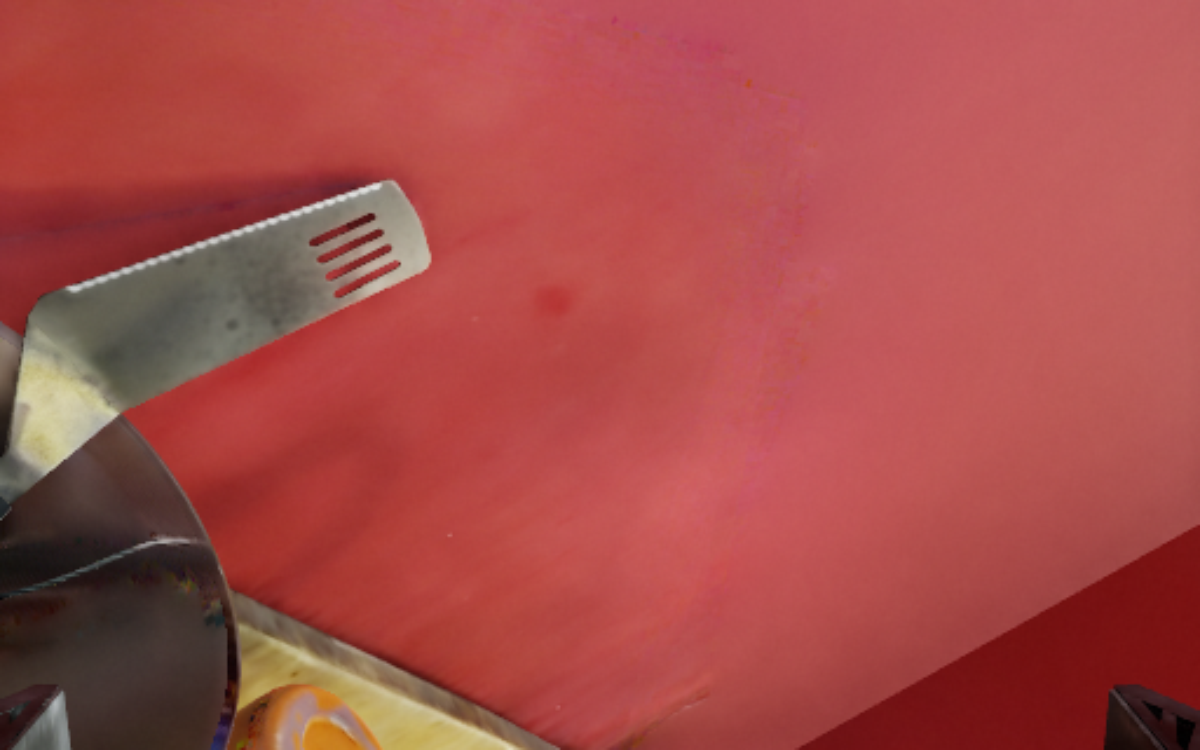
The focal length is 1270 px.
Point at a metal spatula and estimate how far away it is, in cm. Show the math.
Location: (155, 326)
Endpoints: (11, 412), (398, 185)
Apparent span = √((398 - 11)² + (412 - 185)²) = 449 px
Actual span ≈ 14.2 cm
Distance from the camera = focal length × actual span / apparent span = 1270 × 14.2 / 449 = 40.2 cm
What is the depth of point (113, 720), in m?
0.405
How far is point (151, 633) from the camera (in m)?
0.418
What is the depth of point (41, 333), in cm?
39.5
